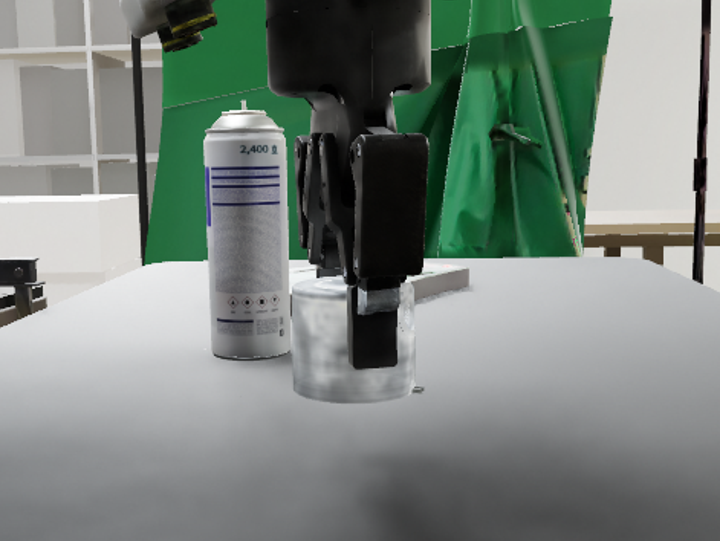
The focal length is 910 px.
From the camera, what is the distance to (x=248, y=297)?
2.148ft

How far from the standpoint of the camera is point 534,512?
14.96 inches

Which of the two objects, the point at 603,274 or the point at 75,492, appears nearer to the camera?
the point at 75,492

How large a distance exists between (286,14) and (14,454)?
0.258m

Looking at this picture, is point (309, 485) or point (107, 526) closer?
point (107, 526)

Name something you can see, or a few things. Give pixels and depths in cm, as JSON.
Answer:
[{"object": "white can", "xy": [260, 286], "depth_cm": 65.6}]

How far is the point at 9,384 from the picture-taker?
60.2 cm

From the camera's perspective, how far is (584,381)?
59.4 centimetres

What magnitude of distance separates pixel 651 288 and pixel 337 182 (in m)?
0.668

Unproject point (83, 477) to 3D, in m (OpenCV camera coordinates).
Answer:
(-0.130, 0.097, 0.424)

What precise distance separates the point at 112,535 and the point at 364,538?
10.0 cm

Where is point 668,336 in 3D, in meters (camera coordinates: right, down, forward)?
(0.243, 0.052, 0.730)

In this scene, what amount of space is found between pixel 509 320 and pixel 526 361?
0.528 feet

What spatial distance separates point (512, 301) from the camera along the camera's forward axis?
2.981 feet

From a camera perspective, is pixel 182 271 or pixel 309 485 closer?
pixel 309 485

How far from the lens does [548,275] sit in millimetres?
1092

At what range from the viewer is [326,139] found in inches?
15.97

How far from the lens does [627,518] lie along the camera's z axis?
373mm
